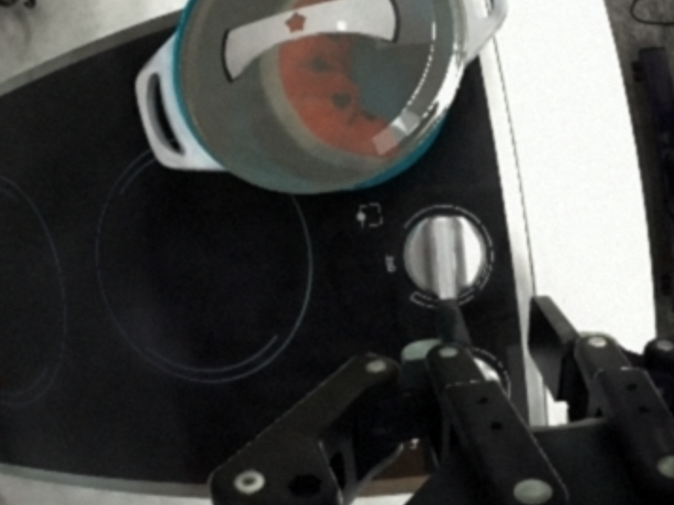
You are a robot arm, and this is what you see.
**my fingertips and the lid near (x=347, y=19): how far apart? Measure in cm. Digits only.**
11

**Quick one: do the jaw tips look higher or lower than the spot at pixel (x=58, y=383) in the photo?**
Higher

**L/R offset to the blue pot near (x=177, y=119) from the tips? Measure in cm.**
left: 12

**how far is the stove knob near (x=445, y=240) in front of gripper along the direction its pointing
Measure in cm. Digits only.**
7

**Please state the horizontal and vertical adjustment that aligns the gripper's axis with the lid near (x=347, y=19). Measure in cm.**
left: 5, then up: 10

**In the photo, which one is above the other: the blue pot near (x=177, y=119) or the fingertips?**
The blue pot near (x=177, y=119)

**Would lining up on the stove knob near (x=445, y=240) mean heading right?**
No

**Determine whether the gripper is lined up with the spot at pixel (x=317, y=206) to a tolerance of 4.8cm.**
No

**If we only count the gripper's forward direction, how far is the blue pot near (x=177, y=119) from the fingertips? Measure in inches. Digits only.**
1

